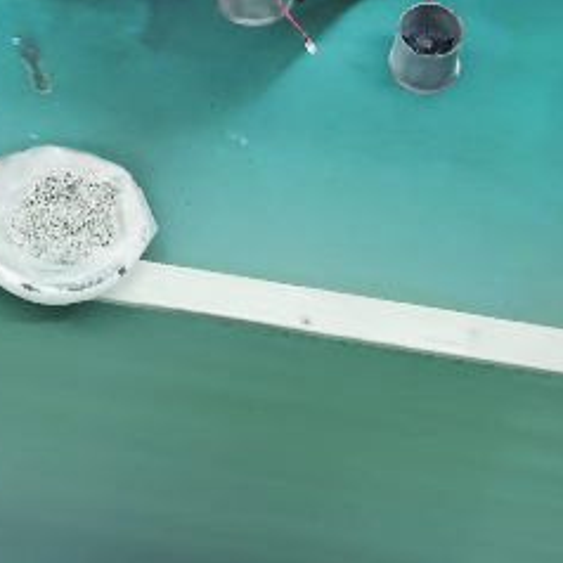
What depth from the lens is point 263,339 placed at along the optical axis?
3.079 ft

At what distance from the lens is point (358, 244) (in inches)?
37.88

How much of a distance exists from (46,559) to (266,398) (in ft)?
0.619

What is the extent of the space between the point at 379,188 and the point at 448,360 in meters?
0.148

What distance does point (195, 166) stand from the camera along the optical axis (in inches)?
38.78

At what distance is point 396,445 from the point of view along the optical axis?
910mm

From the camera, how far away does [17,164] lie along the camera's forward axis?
0.974 m

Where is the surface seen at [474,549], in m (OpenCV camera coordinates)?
(0.134, 0.186, 0.884)

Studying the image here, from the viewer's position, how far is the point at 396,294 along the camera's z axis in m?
0.947

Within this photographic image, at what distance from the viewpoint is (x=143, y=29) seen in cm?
103.2

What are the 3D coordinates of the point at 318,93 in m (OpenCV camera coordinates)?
(0.030, -0.153, 1.011)

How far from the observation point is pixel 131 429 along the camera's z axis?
91.2 cm

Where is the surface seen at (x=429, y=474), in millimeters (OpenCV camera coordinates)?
(106, 137, 903)

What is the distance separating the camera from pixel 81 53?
1.022 metres

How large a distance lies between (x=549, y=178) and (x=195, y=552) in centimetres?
39.6

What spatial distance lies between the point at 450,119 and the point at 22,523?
451 millimetres
